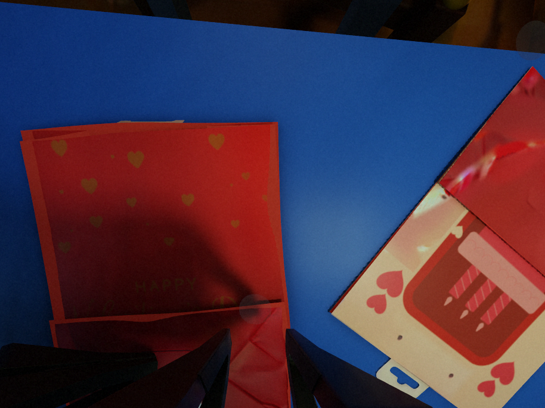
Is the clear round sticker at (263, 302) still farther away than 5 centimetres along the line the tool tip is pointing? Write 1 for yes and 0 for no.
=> 0
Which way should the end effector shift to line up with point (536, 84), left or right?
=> Right
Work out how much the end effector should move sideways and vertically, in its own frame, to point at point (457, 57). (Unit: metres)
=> Right 0.145 metres, then up 0.186 metres
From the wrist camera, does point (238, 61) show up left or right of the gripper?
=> Left
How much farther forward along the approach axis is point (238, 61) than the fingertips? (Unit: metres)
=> 0.040 metres
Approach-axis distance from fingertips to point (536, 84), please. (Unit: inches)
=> 1.8 inches
